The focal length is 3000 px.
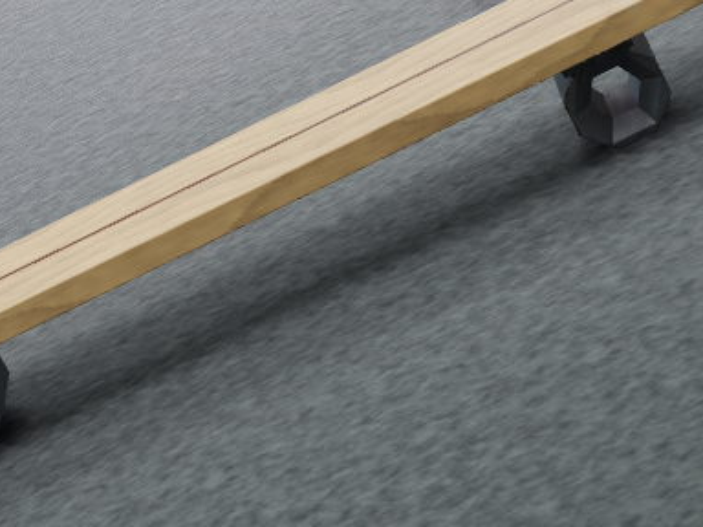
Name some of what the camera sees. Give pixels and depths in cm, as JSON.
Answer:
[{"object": "bench", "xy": [465, 77], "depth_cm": 46.8}]

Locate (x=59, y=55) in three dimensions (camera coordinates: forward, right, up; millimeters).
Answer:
(696, -68, 48)

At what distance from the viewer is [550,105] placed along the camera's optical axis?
511 mm

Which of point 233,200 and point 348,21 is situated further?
point 348,21

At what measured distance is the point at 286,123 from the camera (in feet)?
1.608

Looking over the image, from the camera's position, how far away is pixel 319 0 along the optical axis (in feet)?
2.076

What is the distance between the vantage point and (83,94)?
0.657 m

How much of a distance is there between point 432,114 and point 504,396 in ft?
0.213

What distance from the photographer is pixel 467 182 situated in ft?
1.631

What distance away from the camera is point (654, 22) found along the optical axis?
462 mm

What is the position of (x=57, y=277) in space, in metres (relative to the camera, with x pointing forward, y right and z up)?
(0.476, -0.047, -0.002)

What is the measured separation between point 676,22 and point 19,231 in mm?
146

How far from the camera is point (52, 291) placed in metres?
0.474

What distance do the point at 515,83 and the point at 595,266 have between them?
3.8 centimetres

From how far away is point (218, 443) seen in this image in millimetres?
450

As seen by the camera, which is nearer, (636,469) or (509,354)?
(636,469)

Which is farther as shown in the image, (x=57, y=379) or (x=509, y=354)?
(x=57, y=379)

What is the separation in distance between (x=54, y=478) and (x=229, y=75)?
0.542 ft
